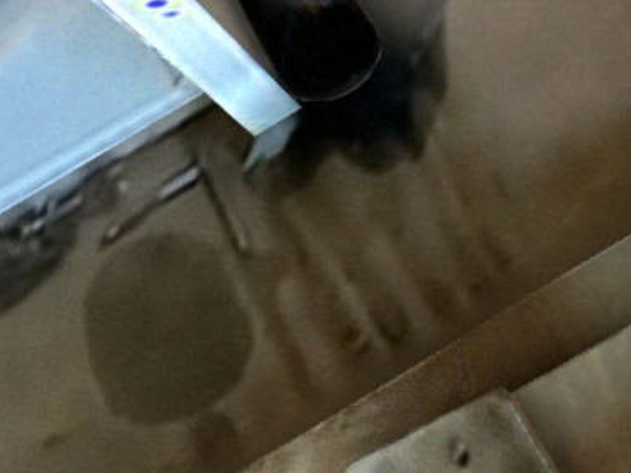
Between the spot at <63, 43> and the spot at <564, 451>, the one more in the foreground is the spot at <564, 451>.
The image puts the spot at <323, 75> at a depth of 38 cm.
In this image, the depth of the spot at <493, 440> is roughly 30 cm.
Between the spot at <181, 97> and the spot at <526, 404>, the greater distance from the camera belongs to the spot at <181, 97>.
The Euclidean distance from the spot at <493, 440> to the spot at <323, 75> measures 13 cm.
